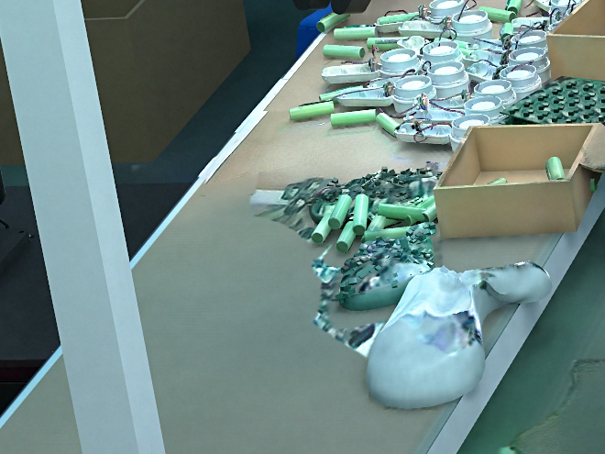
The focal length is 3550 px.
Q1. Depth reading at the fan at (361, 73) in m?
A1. 3.96

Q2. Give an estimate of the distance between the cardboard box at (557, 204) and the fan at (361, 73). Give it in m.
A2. 0.52

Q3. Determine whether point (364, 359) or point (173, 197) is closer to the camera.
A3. point (364, 359)

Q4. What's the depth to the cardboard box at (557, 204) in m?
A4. 3.49

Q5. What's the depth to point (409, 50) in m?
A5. 3.97

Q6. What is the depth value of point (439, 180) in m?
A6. 3.54

